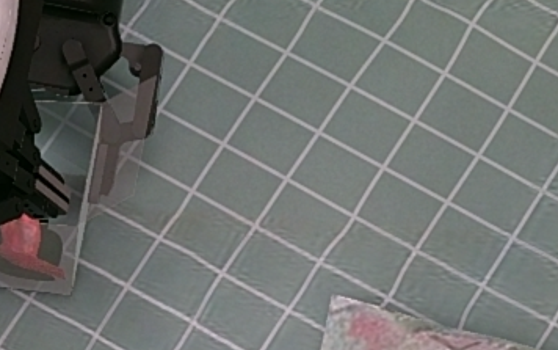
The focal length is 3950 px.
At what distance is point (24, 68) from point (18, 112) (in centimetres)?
2.5

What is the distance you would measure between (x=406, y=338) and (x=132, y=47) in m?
0.247

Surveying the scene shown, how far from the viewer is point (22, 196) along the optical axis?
223.7cm

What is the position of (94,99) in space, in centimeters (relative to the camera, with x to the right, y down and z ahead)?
(-11.4, -4.7, 244.0)

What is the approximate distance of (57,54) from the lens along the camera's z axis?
2.447 metres

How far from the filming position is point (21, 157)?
7.330 ft

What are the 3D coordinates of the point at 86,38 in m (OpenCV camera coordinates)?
(-0.119, -0.085, 2.447)

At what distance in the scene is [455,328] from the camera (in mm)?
2451

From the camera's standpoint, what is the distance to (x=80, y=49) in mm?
2438

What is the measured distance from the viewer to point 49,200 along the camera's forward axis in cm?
225.6

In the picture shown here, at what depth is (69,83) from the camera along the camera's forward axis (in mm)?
2447

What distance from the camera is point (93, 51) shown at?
8.027 ft

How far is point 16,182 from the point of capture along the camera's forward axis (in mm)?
2224

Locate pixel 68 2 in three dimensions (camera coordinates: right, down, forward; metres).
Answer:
(-0.129, -0.106, 2.423)

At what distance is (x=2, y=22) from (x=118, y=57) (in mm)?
363
